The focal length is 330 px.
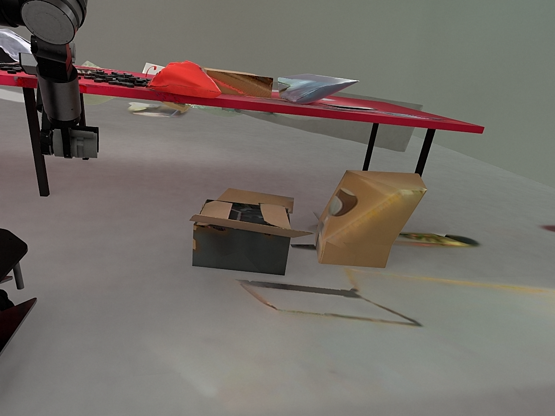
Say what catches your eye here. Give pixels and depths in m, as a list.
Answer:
- shiny plastic bag (294, 86): 2.148 m
- red cloth bag (190, 85): 1.655 m
- open carton (249, 243): 1.551 m
- brown carton (230, 80): 1.976 m

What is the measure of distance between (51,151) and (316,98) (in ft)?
4.85

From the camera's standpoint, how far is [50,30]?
715 millimetres

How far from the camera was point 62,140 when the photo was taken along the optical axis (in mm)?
975

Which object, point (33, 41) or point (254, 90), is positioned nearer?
point (33, 41)

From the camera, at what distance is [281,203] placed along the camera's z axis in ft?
6.25

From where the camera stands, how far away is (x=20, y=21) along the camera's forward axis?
0.72 m

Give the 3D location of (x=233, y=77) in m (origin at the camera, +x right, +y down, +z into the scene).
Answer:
(-0.263, -0.774, 1.975)

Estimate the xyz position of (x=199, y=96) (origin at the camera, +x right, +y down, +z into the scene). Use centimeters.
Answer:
(-39.4, -56.3, 168.2)

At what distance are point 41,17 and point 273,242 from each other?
1123 mm

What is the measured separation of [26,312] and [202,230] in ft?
2.27

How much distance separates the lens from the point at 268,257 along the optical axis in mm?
1581

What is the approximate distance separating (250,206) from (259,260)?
13.76 inches

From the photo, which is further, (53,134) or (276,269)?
(276,269)

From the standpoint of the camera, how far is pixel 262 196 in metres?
1.94

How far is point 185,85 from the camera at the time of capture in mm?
1649

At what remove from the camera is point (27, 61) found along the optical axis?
3.773 ft
